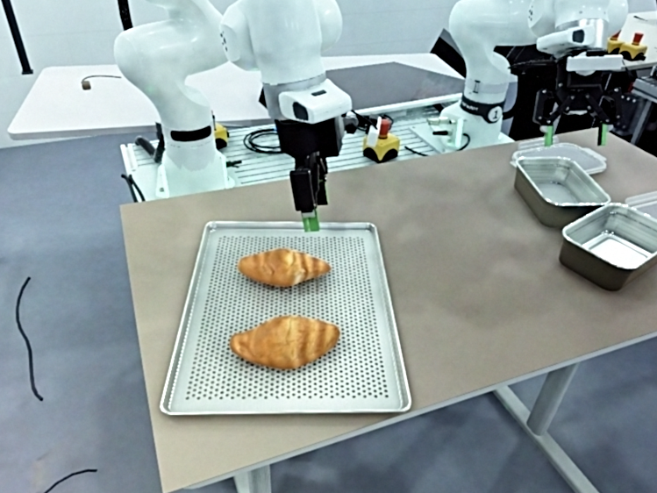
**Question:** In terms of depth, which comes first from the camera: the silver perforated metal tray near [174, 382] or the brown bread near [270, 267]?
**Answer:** The silver perforated metal tray

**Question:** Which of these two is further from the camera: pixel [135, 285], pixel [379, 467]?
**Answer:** Pixel [379, 467]

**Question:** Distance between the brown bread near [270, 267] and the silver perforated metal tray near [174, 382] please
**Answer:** 8.9 in

